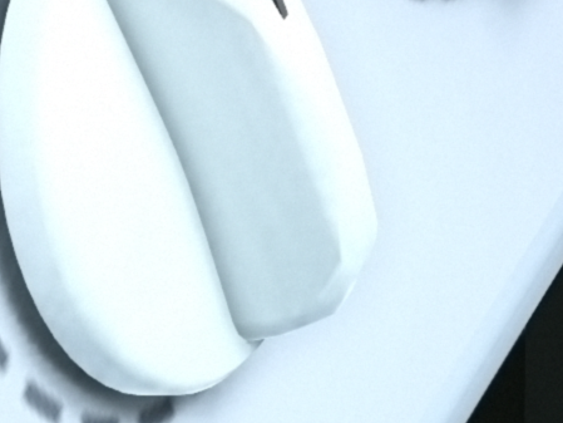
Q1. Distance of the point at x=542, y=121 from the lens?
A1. 47.4 cm

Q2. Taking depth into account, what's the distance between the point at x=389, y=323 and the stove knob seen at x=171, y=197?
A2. 5.9 cm

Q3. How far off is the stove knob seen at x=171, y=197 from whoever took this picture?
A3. 39.0 cm

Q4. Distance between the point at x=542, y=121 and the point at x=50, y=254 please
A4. 10.8 cm

